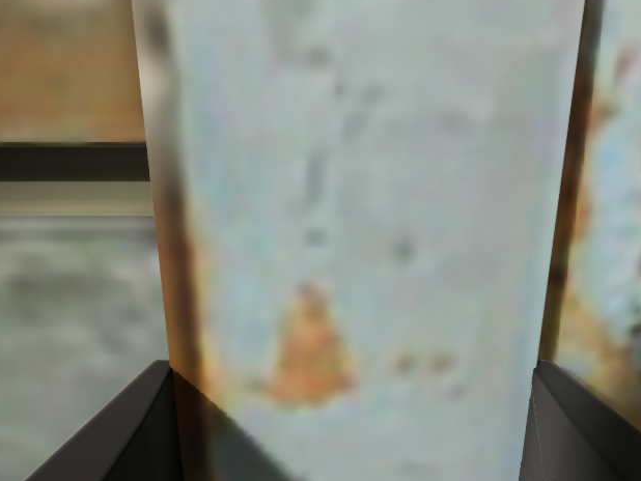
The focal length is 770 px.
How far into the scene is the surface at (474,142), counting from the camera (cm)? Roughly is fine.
8 centimetres.
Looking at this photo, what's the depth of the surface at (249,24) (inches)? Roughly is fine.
3 inches.
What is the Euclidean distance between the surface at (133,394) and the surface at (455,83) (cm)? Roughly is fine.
5 centimetres.
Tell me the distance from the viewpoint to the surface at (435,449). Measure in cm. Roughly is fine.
9 centimetres.
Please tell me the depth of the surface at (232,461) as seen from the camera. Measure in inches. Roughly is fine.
4 inches.
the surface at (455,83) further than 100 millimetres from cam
No.
